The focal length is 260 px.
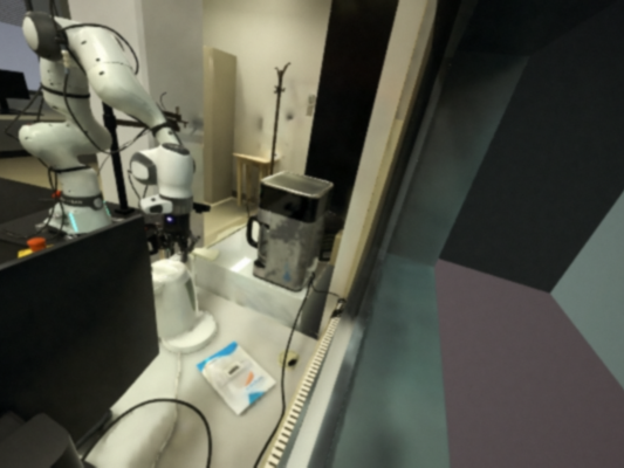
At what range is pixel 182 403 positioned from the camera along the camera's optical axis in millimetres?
659

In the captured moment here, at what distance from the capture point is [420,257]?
686 millimetres

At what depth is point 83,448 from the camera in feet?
1.819

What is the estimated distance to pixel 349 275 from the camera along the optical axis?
0.879 meters

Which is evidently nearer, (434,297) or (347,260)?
(434,297)

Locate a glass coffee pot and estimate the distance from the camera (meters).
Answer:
(264, 243), 0.915 meters

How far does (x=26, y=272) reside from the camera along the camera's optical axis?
297mm

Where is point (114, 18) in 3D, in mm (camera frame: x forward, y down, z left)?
(1271, -1054, 965)

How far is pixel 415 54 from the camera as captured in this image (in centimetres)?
61.3

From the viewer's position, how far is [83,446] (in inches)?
21.97

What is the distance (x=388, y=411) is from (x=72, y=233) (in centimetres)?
120.6

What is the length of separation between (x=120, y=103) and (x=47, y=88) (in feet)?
0.943

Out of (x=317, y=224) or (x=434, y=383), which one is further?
(x=317, y=224)

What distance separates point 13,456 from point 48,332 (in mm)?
124

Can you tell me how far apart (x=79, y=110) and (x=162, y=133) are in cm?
31.4

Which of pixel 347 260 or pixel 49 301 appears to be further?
pixel 347 260

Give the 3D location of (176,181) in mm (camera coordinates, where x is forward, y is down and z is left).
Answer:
(689, -137, 358)

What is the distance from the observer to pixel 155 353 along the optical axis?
1.826 feet
